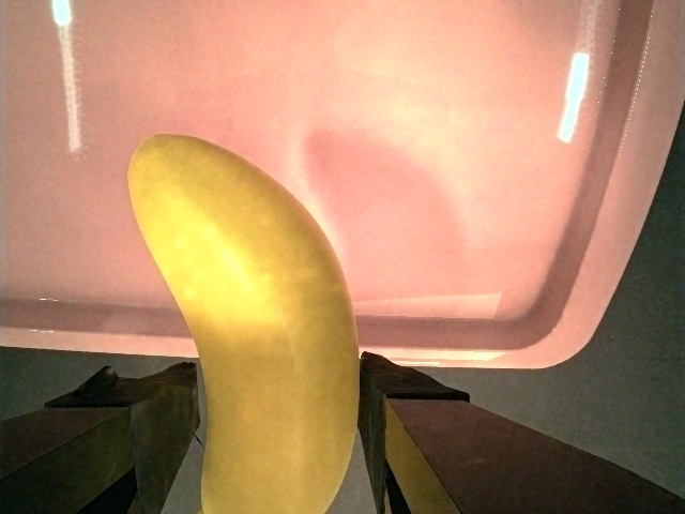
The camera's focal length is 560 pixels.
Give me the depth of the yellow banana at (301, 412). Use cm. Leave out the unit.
9
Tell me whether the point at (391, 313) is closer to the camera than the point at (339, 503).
Yes.
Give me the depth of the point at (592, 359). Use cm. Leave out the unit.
31
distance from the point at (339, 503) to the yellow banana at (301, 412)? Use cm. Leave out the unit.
29
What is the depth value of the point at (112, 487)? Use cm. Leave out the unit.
9
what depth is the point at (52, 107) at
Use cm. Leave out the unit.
15
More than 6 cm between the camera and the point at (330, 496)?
Yes.
